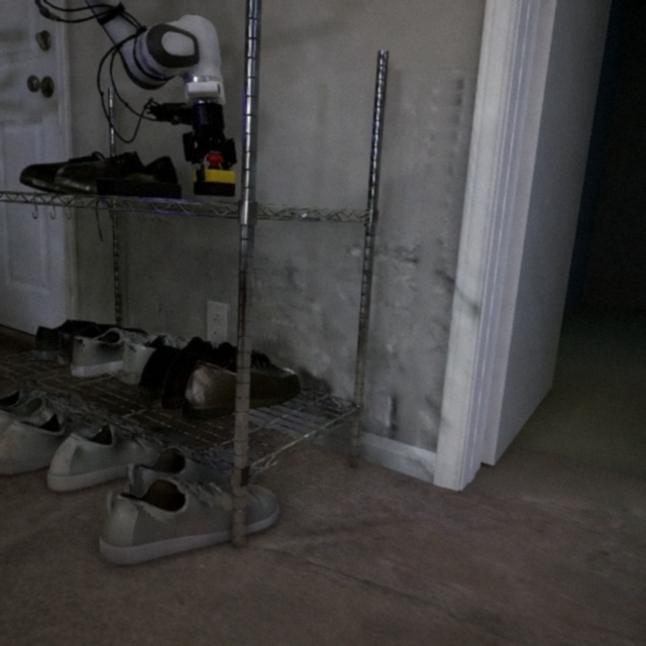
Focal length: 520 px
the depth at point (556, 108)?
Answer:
approximately 118.5 cm
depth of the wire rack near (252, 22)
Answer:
approximately 72.5 cm
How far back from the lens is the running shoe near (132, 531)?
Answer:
approximately 83.9 cm
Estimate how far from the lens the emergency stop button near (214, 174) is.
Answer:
approximately 117.2 cm
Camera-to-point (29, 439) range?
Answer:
approximately 110.1 cm
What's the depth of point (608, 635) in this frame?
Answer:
approximately 75.7 cm
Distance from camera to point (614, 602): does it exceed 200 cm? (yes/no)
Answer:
no
